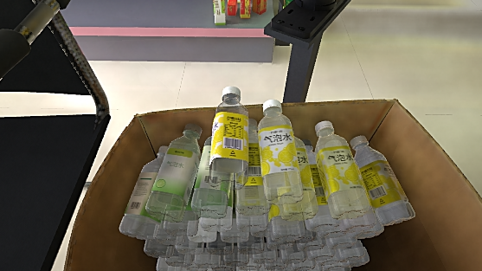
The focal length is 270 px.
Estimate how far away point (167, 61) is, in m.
1.280
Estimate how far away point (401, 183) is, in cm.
50.2
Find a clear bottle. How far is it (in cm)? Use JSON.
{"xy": [221, 170], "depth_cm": 37.2}
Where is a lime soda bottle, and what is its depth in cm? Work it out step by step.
Location: (178, 176)
Edge pixels: (161, 219), (193, 123)
Size in the image = √((193 - 161)² + (219 - 123)²) = 101 px
True size ≈ 16.9 cm
Distance from the camera = focal length · true size / size in the image = 270 · 16.9 / 101 = 45.2 cm
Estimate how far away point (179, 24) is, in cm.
115.6
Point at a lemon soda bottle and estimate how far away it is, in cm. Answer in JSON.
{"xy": [285, 186], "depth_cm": 36.1}
